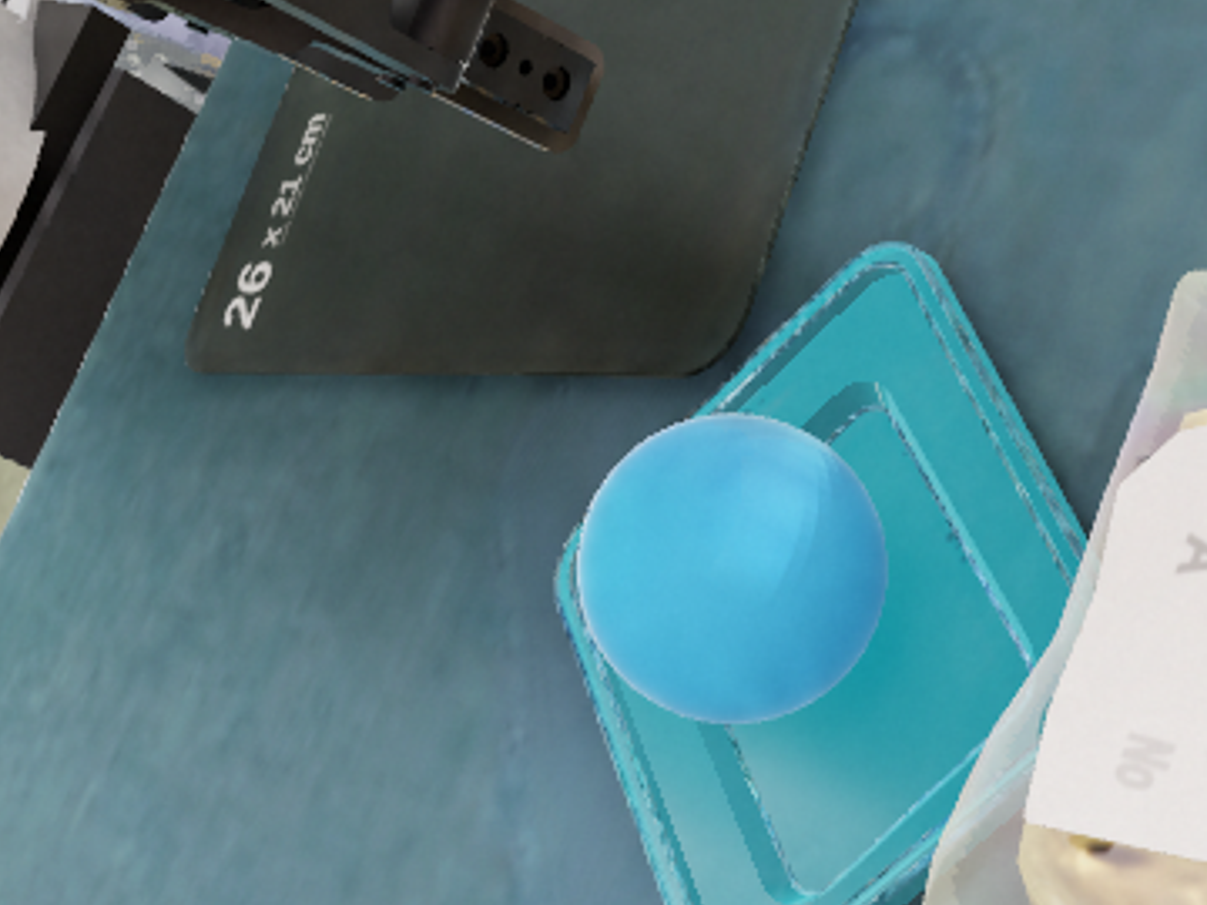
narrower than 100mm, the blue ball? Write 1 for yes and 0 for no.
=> 1
